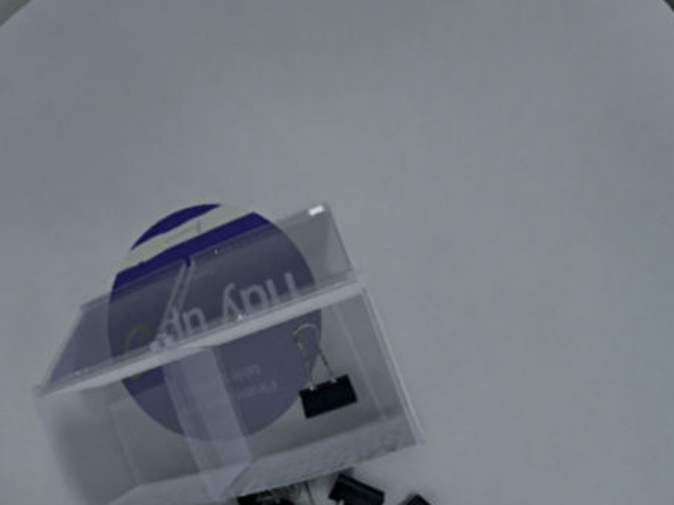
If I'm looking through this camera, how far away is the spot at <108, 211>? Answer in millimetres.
212 mm
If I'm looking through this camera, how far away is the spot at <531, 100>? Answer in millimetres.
202 mm
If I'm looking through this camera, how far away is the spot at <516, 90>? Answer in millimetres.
204 mm
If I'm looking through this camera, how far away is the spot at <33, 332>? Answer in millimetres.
203 mm
